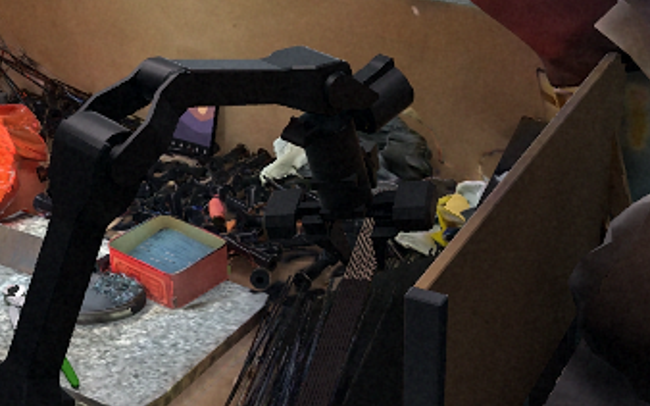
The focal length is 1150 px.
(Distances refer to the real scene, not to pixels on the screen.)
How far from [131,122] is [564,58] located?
2.501ft

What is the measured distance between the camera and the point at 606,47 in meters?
1.29

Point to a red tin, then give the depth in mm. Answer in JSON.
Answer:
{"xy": [191, 289], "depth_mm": 1371}

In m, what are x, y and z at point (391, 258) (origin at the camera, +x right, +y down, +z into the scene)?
(0.084, 0.070, 1.449)

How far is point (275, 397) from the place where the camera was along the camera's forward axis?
1228 millimetres

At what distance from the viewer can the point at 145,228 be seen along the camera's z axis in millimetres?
1450

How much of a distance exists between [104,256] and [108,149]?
0.50 metres

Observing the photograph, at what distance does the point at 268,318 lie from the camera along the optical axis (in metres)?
1.35

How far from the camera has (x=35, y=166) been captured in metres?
1.65

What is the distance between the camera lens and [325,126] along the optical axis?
3.771 ft

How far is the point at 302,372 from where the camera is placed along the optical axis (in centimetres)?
125.1

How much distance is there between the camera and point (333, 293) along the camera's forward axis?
53.75 inches

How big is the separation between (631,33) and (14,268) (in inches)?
31.28

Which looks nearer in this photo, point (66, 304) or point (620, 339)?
point (66, 304)

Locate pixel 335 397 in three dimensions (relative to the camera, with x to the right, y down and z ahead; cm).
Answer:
(1.1, 19.9, 117.7)

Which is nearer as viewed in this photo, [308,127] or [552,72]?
[308,127]

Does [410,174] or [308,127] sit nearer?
[308,127]

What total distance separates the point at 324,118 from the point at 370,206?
0.12 metres
